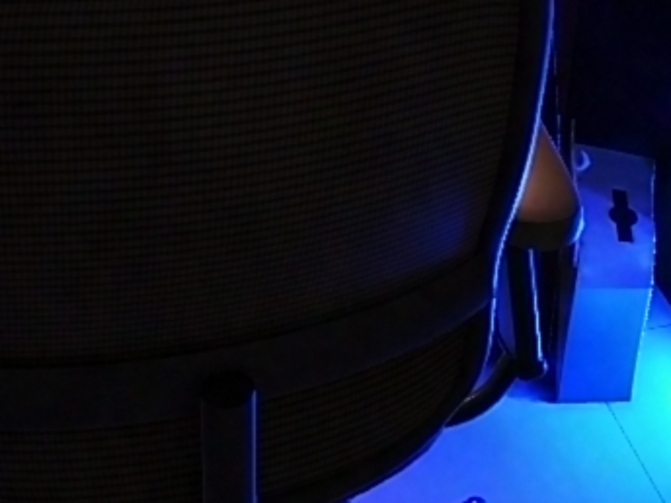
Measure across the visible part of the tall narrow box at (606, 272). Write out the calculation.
Real span ≈ 36.4 cm
Opposite edges: (599, 403), (614, 150)
Apparent span = √((614 − 599)² + (403 − 150)²) = 253 px
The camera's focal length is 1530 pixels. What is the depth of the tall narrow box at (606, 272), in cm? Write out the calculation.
Depth = focal length × real span / apparent span = 1530 × 36.4 / 253 = 220.1 cm
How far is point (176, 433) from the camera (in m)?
1.171
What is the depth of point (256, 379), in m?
1.139
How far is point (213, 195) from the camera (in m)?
0.982
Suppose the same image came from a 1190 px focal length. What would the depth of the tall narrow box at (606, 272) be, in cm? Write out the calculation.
Depth = focal length × real span / apparent span = 1190 × 36.4 / 253 = 171.2 cm
